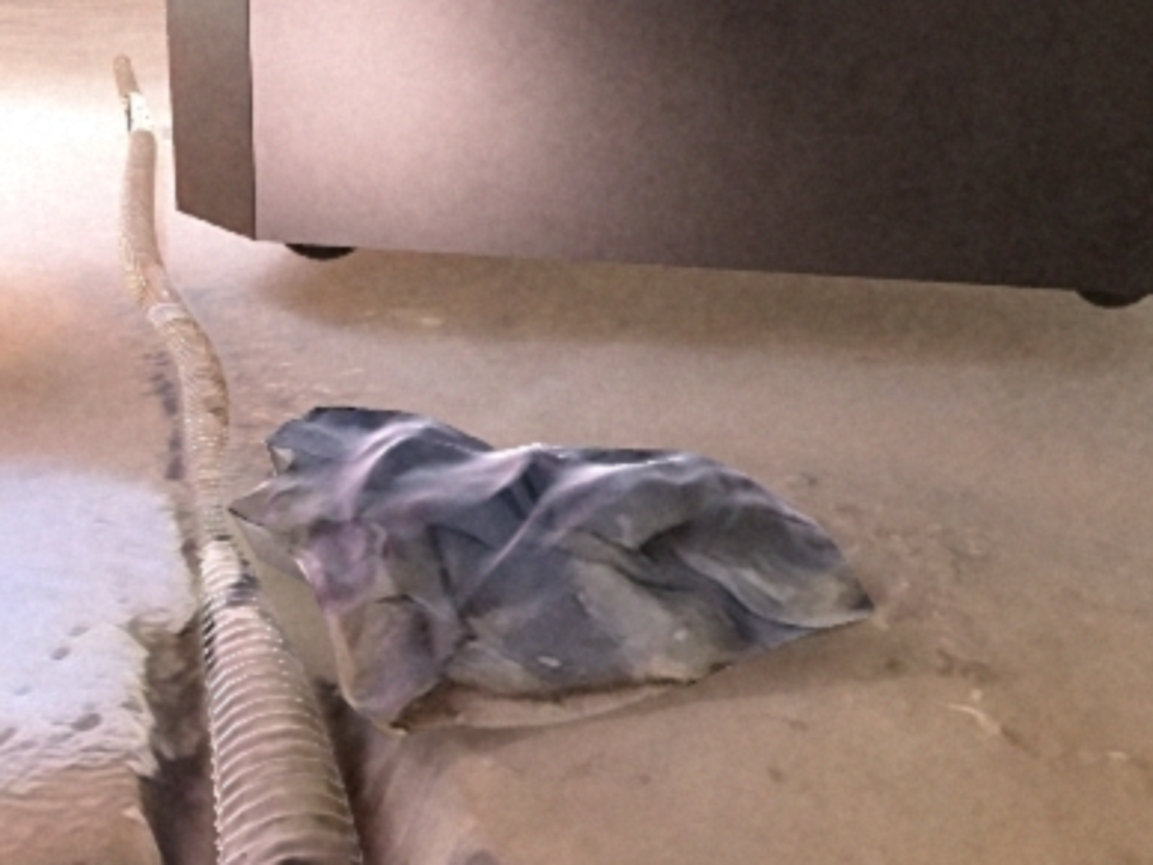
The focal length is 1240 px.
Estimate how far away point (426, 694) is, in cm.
32.1
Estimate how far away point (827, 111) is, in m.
0.598
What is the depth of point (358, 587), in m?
0.359
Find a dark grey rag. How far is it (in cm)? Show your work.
Location: (432, 590)
Edges: (252, 554), (840, 636)
Span in the image = √((840 - 252)² + (636 - 554)²) = 594 px
True span ≈ 18.4 cm
Depth = focal length · true span / span in the image = 1240 · 18.4 / 594 = 38.4 cm
